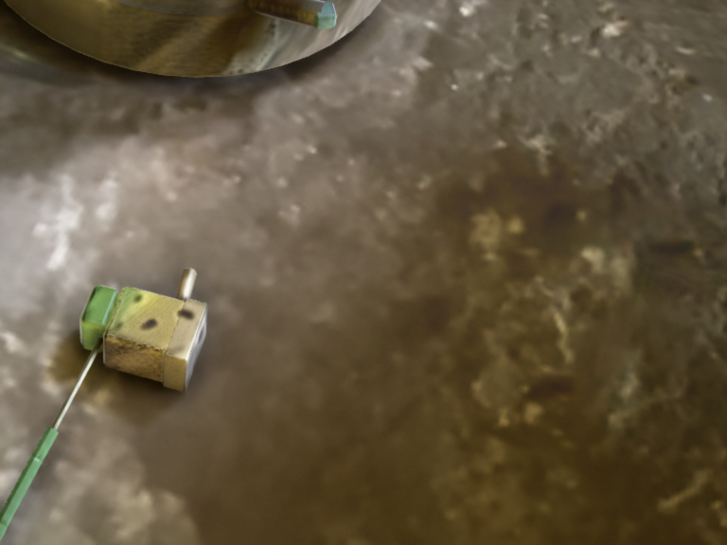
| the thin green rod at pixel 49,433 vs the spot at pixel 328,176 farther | spot at pixel 328,176 |
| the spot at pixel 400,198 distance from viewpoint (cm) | 79.7 |
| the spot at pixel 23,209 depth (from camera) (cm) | 76.8 |
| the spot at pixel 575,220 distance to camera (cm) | 80.2 |
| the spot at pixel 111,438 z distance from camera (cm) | 70.8 |
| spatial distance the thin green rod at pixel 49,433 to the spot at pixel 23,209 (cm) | 12.3 |
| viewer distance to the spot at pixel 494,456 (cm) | 72.5 |
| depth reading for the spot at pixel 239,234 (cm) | 77.5 |
